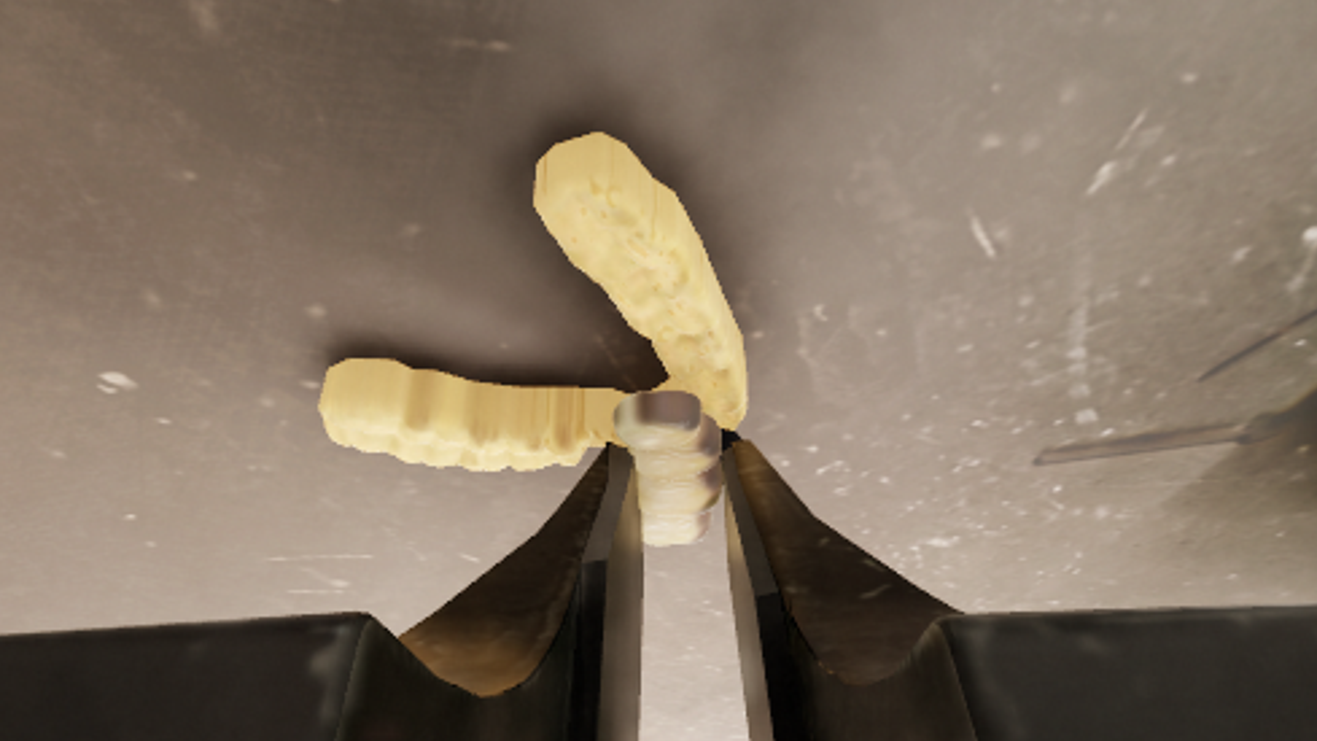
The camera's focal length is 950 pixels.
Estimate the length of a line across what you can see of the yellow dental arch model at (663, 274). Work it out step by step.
Physical size ~ 1.5 cm
Edge pixels: (617, 305), (705, 248)
Size in pixels = sqrt((705 - 617)**2 + (305 - 248)**2) = 105 px
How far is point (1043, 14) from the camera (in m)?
0.112
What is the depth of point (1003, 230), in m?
0.137
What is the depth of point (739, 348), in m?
0.146
